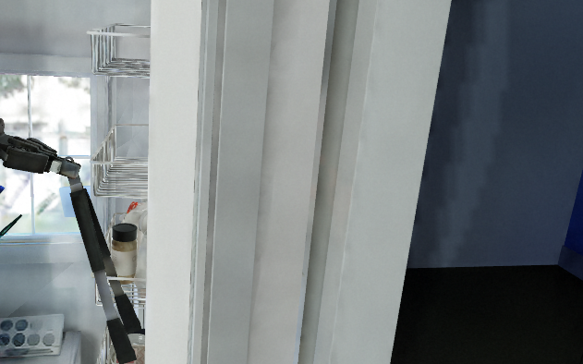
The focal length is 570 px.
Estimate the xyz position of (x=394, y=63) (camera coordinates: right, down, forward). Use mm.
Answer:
(206, -241, 1170)

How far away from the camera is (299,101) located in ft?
4.078

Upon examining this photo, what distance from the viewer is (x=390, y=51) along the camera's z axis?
1.160m

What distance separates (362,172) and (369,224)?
12.5cm

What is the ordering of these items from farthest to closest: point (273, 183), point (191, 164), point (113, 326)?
point (273, 183), point (113, 326), point (191, 164)

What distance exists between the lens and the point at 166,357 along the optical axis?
472 mm

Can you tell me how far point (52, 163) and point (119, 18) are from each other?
1.530 metres

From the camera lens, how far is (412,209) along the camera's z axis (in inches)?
50.84

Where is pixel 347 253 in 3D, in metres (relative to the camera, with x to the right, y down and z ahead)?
(0.123, 0.158, 1.281)

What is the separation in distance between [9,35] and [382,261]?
5.421 ft

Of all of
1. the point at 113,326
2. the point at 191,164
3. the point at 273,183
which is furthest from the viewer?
the point at 273,183

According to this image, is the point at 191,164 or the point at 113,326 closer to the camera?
the point at 191,164

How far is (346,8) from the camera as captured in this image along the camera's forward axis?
1304mm

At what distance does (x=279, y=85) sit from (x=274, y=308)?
0.537 m

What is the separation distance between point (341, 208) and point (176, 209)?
0.882m

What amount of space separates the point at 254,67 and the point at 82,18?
126.1cm

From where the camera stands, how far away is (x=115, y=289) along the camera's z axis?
3.007ft

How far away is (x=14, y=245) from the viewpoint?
2289 mm

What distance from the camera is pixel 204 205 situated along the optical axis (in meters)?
1.254

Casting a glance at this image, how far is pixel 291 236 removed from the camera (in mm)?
1338

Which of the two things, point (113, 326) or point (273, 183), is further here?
point (273, 183)

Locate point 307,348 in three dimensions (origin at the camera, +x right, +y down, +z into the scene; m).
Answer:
(0.040, 0.448, 1.555)

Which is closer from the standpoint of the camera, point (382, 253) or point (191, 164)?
point (191, 164)
